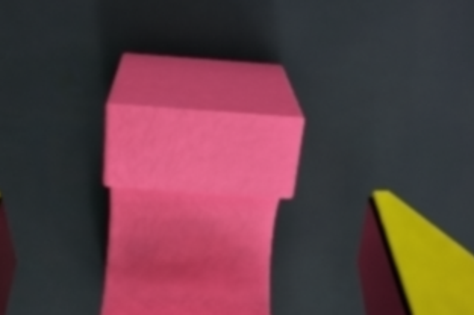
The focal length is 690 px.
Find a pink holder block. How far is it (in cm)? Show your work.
Pixel: (197, 258)
Endpoints: (110, 216), (272, 228)
Size in the image = √((272 - 110)² + (228 - 216)²) = 162 px
Real size ≈ 4.2 cm
Depth = focal length × real size / size in the image = 690 × 4.2 / 162 = 17.9 cm
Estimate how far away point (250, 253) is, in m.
0.180
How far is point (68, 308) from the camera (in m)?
0.211
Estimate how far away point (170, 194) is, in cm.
17.2
